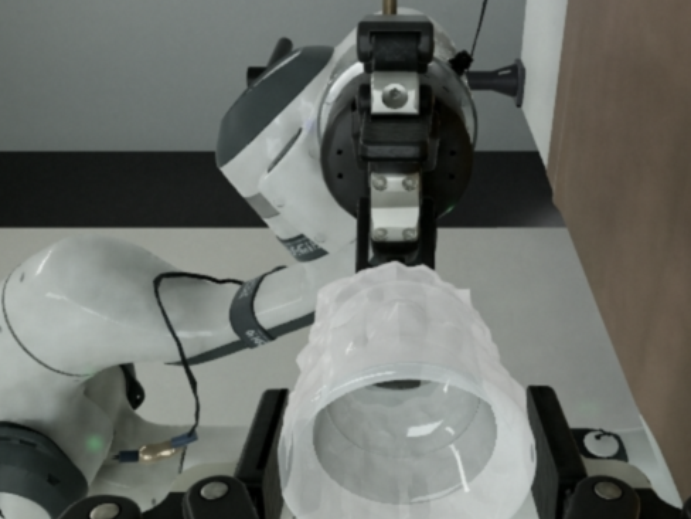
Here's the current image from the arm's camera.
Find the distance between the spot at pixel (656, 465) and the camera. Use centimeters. The spot at pixel (656, 465) sits about 66.9cm away.
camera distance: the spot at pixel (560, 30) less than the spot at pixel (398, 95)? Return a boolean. False
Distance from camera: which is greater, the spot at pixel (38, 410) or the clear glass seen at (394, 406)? The spot at pixel (38, 410), it's more distant.
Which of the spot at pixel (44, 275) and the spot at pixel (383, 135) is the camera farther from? The spot at pixel (44, 275) is deeper.
